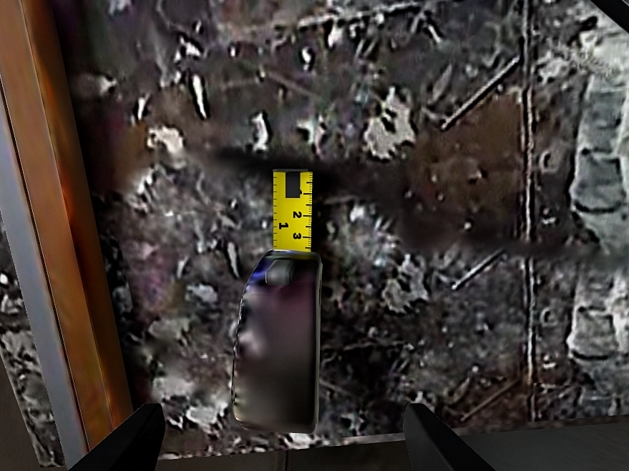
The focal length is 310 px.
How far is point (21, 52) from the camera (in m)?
0.126
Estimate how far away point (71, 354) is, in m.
0.152
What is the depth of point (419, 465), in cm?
7.6
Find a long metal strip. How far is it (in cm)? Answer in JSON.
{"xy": [14, 81], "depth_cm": 12.8}
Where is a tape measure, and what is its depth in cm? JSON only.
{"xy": [260, 372], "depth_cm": 10.7}
